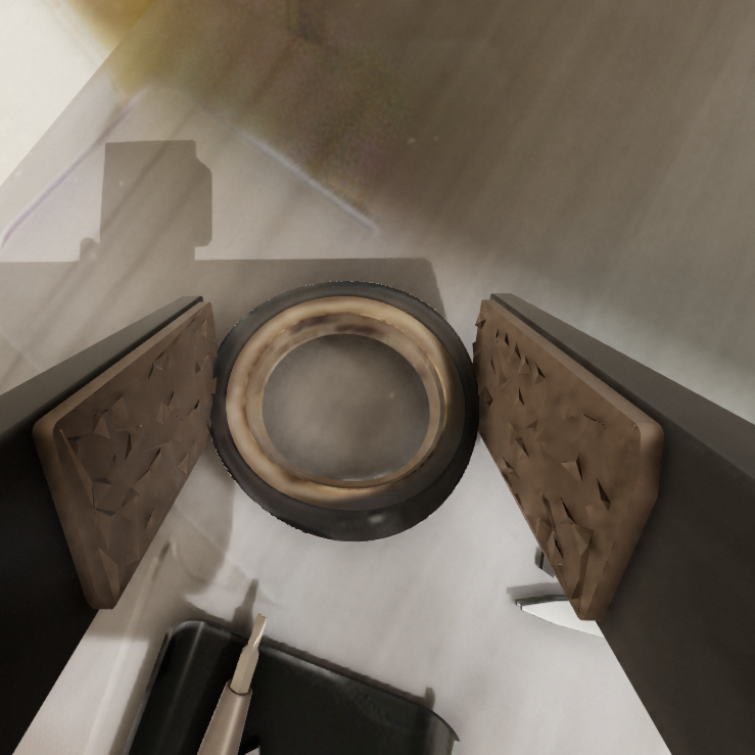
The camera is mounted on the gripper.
What's the grasp width for the black tape roll in cm? Return JSON. Answer: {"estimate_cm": 5.0}
Estimate the camera's range to the black tape roll. (Unit: cm) Return JSON. Answer: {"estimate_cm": 7.5}
